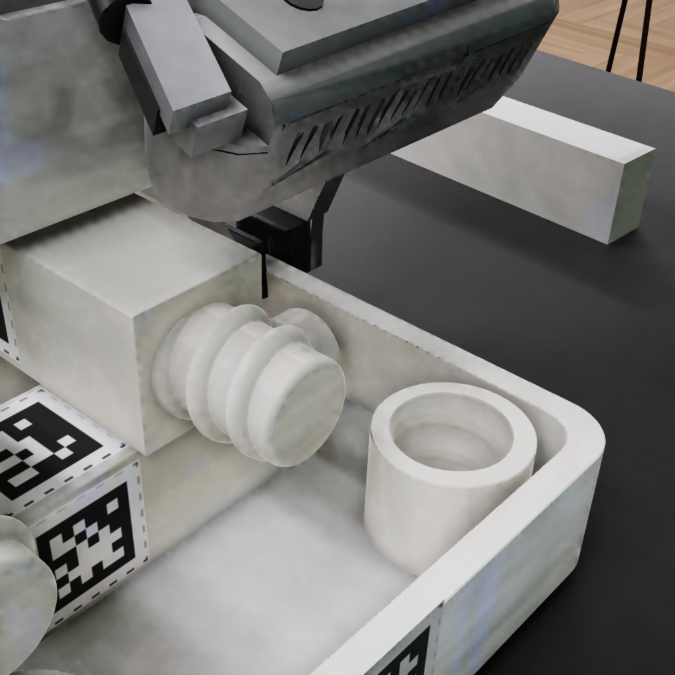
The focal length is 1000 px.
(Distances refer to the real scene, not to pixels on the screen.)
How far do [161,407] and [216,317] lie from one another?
0.020 metres

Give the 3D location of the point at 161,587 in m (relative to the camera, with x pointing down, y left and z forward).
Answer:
(0.048, 0.034, 0.193)

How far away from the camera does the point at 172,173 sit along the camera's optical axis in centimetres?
14.6

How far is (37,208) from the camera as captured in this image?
0.582 ft

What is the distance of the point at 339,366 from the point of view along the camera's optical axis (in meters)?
0.170

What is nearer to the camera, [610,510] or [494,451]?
[494,451]

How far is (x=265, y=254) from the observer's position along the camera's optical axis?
24.4cm

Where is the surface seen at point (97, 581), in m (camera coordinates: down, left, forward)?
(0.046, 0.045, 0.187)

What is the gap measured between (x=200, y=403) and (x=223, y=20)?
6.2cm

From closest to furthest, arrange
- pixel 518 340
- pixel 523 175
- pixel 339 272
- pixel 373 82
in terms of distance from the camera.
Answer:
pixel 373 82
pixel 518 340
pixel 339 272
pixel 523 175

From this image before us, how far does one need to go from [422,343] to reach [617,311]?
0.351 ft

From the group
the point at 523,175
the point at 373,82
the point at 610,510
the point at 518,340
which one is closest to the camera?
the point at 373,82

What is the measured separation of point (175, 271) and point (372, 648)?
0.072 m

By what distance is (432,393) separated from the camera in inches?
8.17

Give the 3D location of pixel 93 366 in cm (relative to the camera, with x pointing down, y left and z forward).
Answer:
(0.5, 4.4, 18.0)

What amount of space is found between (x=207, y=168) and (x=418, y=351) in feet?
0.299

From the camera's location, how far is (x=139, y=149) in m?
0.189

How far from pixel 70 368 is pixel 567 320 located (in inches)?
6.50

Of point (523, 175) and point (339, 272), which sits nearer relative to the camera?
point (339, 272)

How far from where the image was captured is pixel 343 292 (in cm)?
24.0

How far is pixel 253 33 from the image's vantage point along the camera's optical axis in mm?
138

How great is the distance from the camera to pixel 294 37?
0.456 feet

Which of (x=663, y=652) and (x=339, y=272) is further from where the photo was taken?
(x=339, y=272)
